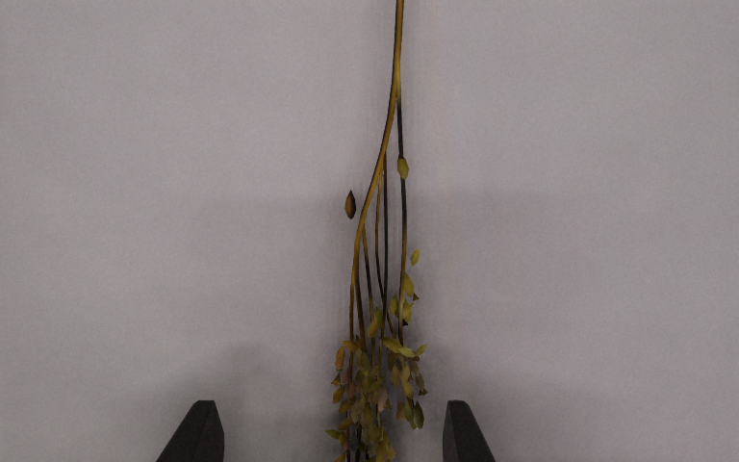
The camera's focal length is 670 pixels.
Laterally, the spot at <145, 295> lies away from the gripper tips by 4.0 cm to the left.
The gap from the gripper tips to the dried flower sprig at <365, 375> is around 1.7 cm.
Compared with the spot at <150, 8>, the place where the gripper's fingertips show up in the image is lower.
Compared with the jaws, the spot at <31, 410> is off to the left.
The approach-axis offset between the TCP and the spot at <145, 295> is 2.8 cm.
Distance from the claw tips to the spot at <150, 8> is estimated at 8.2 cm.
